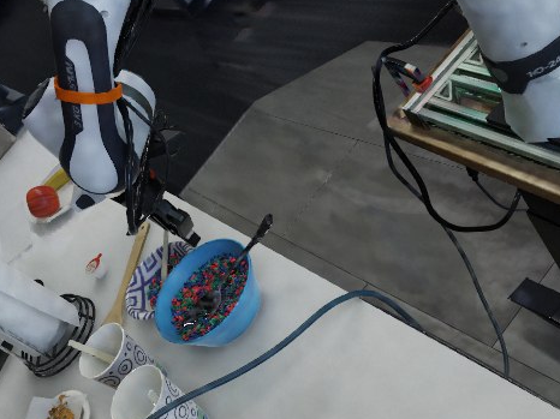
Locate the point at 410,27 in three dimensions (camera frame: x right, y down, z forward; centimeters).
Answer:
(51.6, -72.2, 273.4)

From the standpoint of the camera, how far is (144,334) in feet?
3.52

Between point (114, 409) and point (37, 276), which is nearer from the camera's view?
point (114, 409)

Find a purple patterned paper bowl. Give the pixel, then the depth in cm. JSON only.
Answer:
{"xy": [146, 273], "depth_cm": 113.3}

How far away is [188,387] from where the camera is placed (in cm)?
94.0

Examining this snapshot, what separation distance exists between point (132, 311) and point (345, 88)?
186.3 centimetres

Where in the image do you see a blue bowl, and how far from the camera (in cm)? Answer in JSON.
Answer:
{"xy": [162, 310], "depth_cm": 98.7}

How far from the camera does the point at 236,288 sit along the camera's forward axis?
0.96 metres

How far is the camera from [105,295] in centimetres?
120.9

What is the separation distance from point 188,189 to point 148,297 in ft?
6.17

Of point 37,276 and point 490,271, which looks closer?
point 37,276

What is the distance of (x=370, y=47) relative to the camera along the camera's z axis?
9.211ft

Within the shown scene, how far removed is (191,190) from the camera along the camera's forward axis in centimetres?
294.5

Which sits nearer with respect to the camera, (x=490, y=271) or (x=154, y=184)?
(x=154, y=184)

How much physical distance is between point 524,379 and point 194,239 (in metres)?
0.94

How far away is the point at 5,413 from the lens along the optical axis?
1166mm

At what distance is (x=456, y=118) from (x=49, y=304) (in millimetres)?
734

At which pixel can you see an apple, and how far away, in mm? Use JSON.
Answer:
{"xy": [40, 205], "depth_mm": 1482}

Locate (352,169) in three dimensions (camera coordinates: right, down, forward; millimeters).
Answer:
(258, -139, 2404)

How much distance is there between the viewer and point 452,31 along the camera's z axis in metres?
2.56
